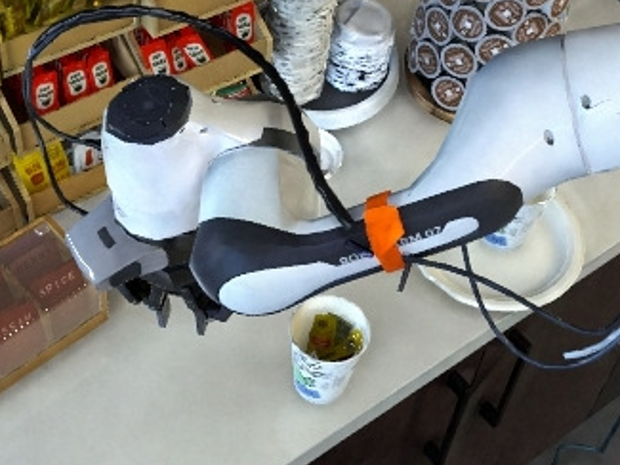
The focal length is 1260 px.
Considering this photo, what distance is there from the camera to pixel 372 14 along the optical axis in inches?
64.56

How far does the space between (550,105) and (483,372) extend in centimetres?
81.8

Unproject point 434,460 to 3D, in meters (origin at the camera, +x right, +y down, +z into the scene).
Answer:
(0.169, 0.311, 1.733)

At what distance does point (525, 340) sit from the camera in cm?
161.8

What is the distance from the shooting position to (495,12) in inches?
60.34

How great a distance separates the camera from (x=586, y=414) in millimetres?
2273

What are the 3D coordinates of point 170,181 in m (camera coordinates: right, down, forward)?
(-0.111, -0.040, 0.994)

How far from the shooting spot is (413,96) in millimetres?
1716

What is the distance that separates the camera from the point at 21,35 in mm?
1309

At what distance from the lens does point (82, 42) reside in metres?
1.37

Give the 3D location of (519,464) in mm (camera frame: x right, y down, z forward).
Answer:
(364, 401, 2205)

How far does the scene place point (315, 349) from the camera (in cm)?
142.9

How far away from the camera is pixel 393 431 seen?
1601mm
